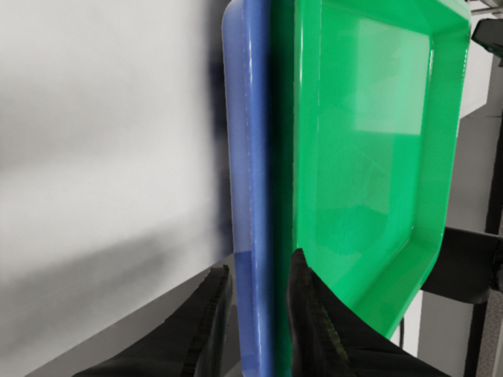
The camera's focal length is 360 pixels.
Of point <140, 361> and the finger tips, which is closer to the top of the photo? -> the finger tips
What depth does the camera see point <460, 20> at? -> 30.6 cm
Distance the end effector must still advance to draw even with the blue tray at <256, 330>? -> 3.3 cm
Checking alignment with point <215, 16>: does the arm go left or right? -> left
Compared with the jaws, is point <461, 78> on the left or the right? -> right
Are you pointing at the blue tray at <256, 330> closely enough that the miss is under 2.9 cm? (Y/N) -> N
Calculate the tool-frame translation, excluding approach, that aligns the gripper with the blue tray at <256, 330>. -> 0.4 cm to the left / 4.6 cm down
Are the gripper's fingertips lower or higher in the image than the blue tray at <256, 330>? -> higher
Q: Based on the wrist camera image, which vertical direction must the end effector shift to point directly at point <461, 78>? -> up
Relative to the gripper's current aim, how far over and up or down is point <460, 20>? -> 17.1 cm to the right / 10.2 cm up
